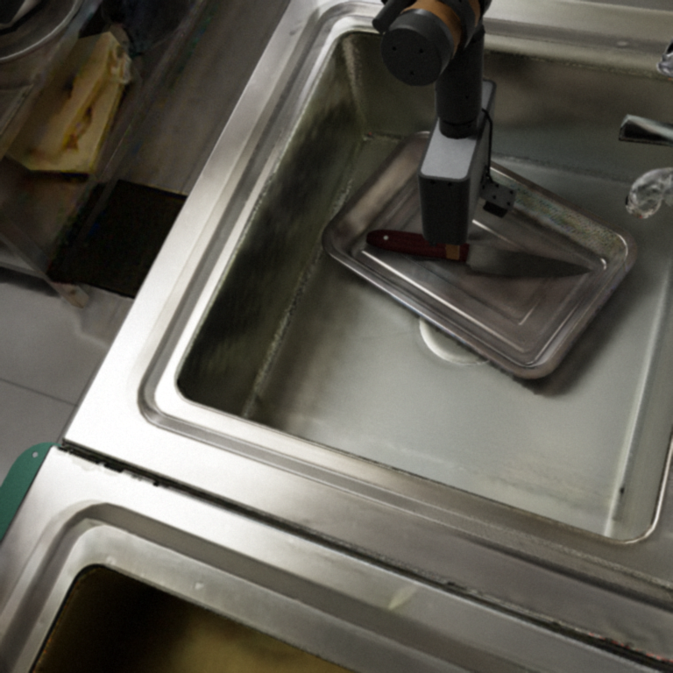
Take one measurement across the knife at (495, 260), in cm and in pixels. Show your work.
Real size ≈ 23.3 cm
Endpoints: (366, 237), (573, 275)
Size in the image = sqrt((573 - 366)^2 + (275 - 237)^2) = 210 px
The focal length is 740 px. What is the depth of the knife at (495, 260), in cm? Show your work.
Depth = focal length * real size / size in the image = 740 * 23.3 / 210 = 82.1 cm
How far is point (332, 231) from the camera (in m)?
0.846
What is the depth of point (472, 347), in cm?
75.7
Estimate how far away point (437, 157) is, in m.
0.670
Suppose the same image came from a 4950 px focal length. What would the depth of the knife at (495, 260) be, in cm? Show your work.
Depth = focal length * real size / size in the image = 4950 * 23.3 / 210 = 549.2 cm
